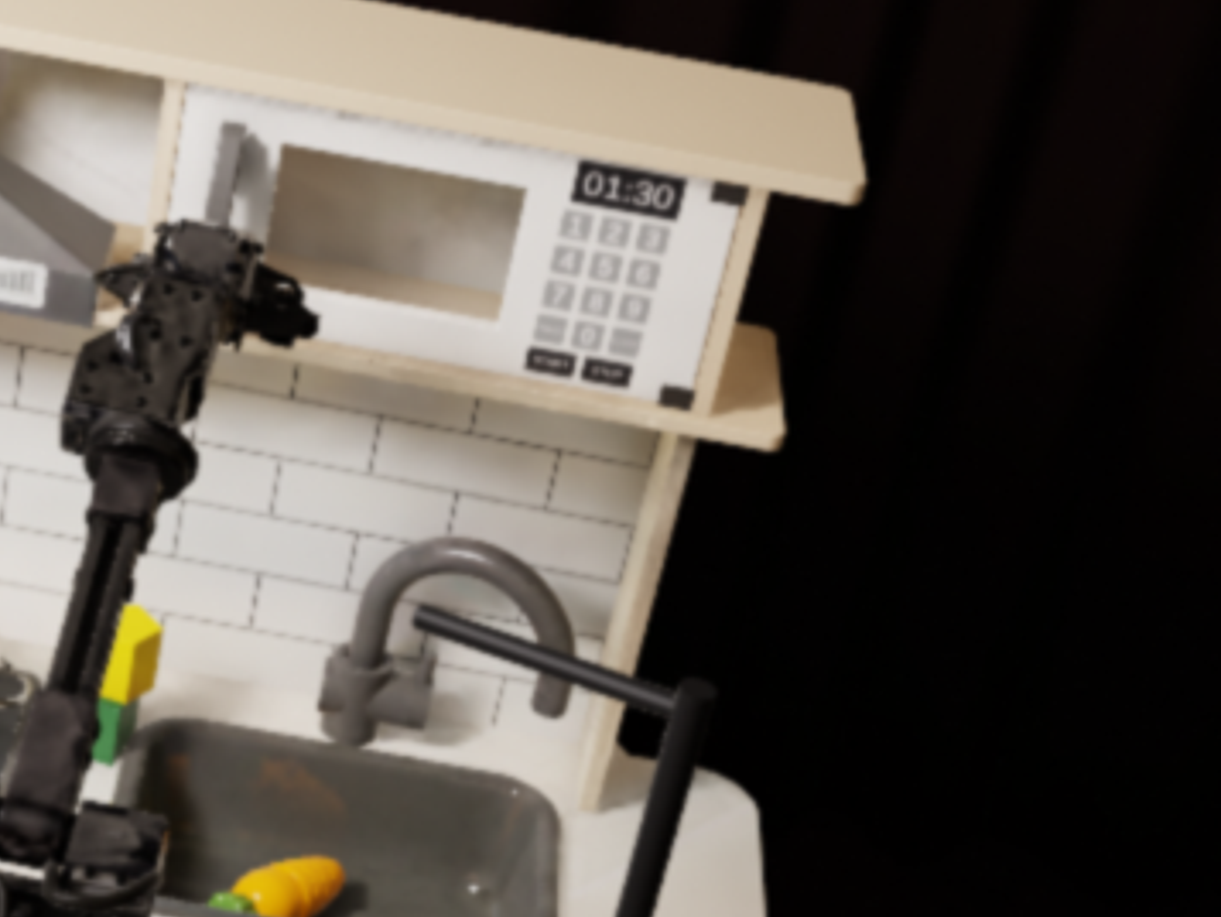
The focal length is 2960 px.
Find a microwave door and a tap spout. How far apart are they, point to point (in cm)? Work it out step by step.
Microwave door: at (446, 254), depth ≈ 146.1 cm
Tap spout: at (429, 559), depth ≈ 160.2 cm
Offset in the image plane ≈ 14.0 cm
Depth offset = 160.2 - 146.1 = 14.1 cm
Distance = √(offset in the image plane² + depth offset²) = √(14.0² + 14.1²) = 19.9 cm
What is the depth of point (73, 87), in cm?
152.2
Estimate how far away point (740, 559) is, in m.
2.50
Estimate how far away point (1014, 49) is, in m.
2.24
